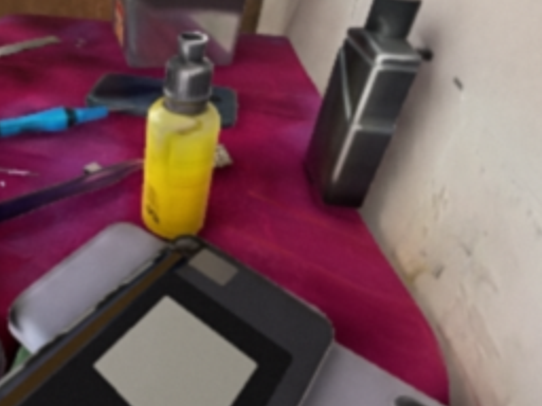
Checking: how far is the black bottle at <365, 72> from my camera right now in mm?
Roughly 226mm.
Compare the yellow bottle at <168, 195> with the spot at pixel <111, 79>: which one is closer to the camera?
The yellow bottle at <168, 195>.
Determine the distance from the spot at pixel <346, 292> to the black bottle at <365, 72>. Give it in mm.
Roughly 108mm.
